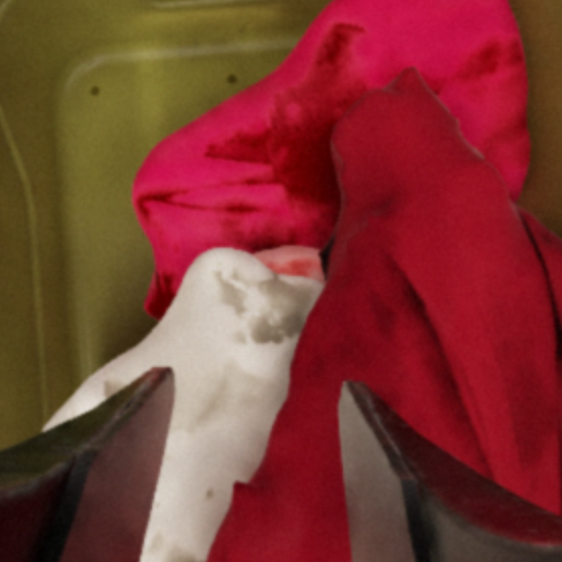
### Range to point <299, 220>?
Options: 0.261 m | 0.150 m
0.261 m

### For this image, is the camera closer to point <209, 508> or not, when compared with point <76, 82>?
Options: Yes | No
Yes

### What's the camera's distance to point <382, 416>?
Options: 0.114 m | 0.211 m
0.114 m

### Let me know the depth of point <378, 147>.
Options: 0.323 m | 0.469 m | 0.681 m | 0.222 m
0.222 m

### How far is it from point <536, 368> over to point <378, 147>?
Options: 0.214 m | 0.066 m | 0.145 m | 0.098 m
0.098 m

